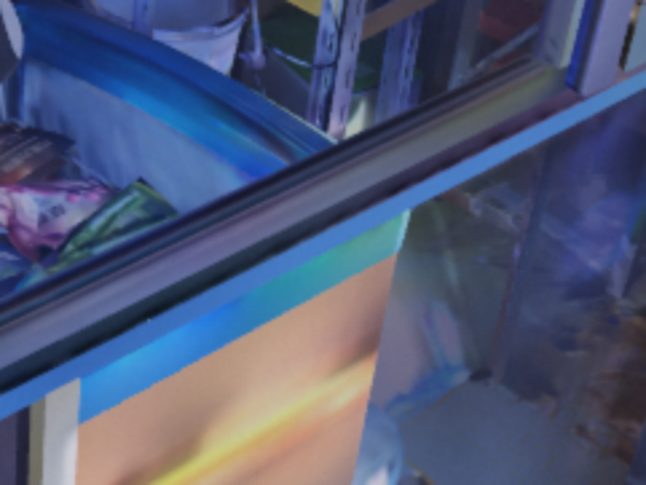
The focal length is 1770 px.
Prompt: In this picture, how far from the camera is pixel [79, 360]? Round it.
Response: 4 ft

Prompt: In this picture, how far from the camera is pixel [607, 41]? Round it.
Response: 6 ft

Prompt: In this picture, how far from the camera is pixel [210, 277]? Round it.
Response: 5 ft

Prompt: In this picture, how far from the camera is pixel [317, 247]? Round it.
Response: 5 ft

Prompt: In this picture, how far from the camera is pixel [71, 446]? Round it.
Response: 5 ft

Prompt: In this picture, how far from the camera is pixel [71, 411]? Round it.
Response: 4 ft

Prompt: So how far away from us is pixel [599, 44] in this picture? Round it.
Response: 6 ft

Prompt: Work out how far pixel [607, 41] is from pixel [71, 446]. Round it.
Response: 2 ft

